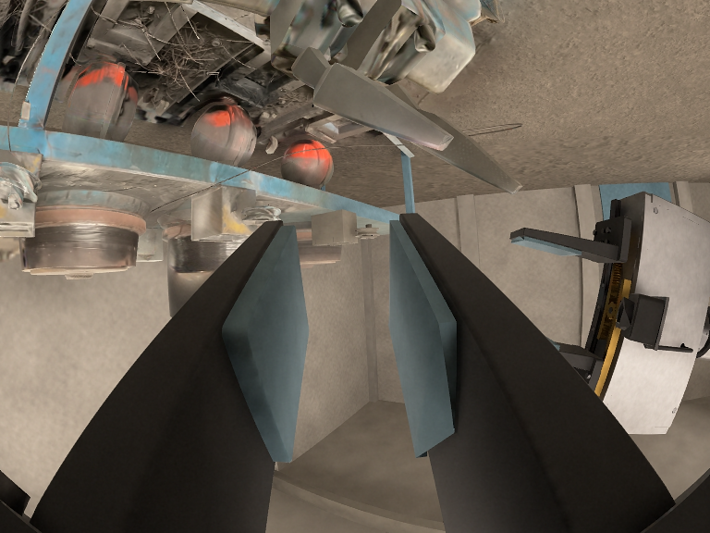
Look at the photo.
Operator: Determine whether the machine seen at (362, 34) is positioned to the right of the gripper in the frame.
Robot: yes
Operator: Report the horizontal and vertical correction that brings the gripper in line with point (640, 302). (in centimeters) Leave out the unit. Count right and up as positive.
Robot: 14.4, -2.7
Operator: Find the depth of the machine seen at (362, 34). (in centimeters) Leave out the unit.
Robot: 17.9
Operator: What lateral correction lines the TCP up with point (665, 213) in centimeters? Leave out the unit. Positive means right.
Robot: 19.6
Operator: Determine the axial distance between the fingertips and point (665, 213). (in centimeters) Leave out the unit.
Robot: 5.0
Operator: What advance is still needed to bring the fingertips level with point (633, 376) in centimeters? Leave out the unit.
Robot: 1.4
